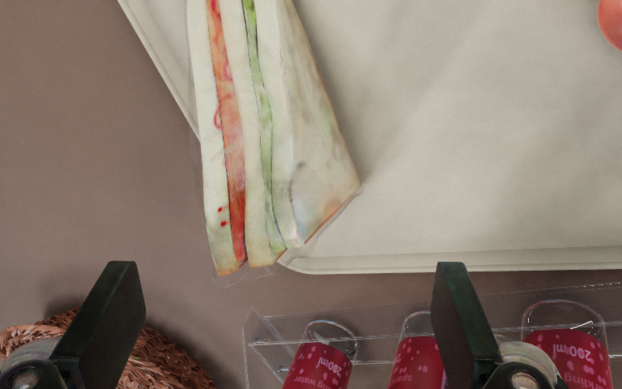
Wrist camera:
Input: How far back from the lens is the surface at column 292, row 382?
Options: 0.198 m | 0.366 m
Output: 0.366 m
Input: Find: distance between gripper tips and the surface at column 482, row 184.
Options: 0.075 m | 0.036 m | 0.160 m
Output: 0.160 m
Input: How far apart are the jaw tips and the sandwich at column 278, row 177?
Options: 0.102 m | 0.059 m
Output: 0.059 m
Input: Is the fingertip distance to the surface at column 466, row 6 shorter than 0.3 m?
Options: No | Yes
Output: Yes
